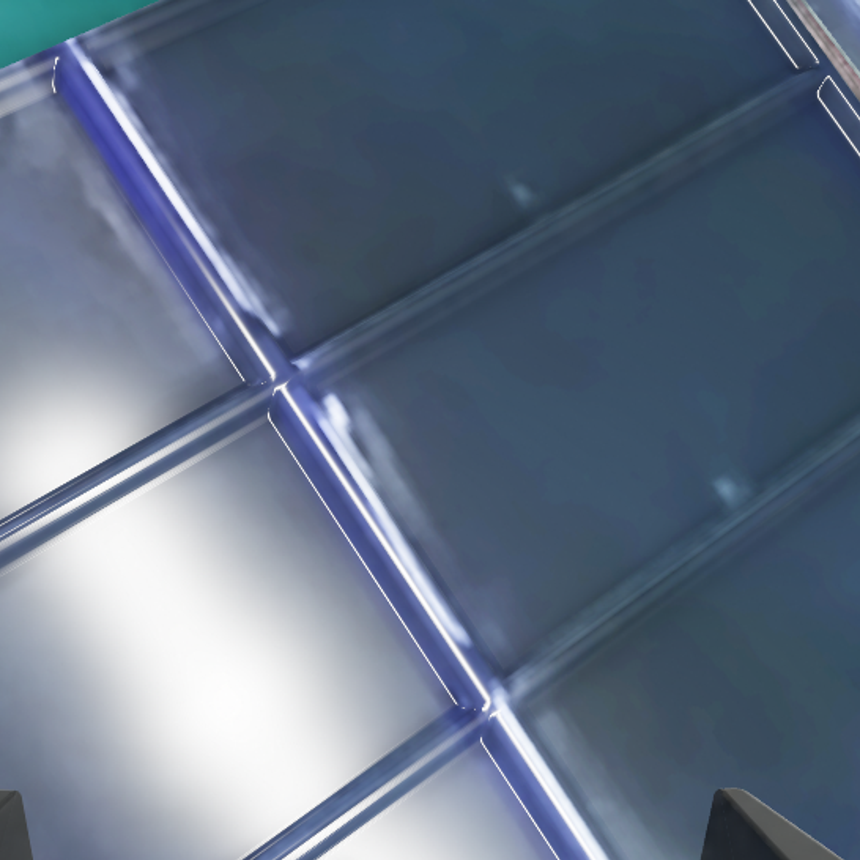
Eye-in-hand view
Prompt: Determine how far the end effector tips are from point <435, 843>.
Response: 0.097 metres

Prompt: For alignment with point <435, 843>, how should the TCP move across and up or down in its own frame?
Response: right 0.012 metres; down 0.068 metres

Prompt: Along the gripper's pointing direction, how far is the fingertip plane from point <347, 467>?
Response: 0.108 metres

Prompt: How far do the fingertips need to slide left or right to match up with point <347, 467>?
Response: left 0.007 metres

